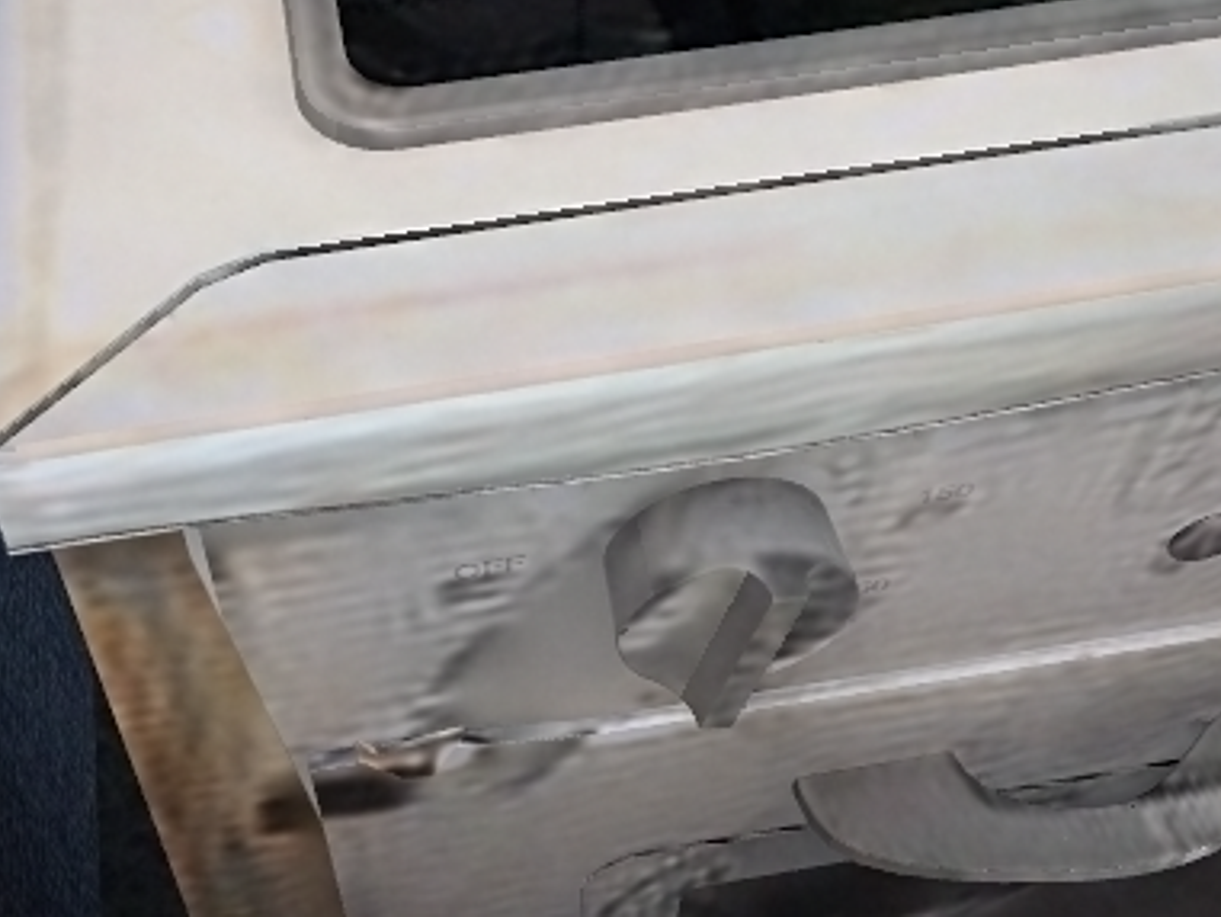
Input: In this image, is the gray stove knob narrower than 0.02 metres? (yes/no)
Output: No
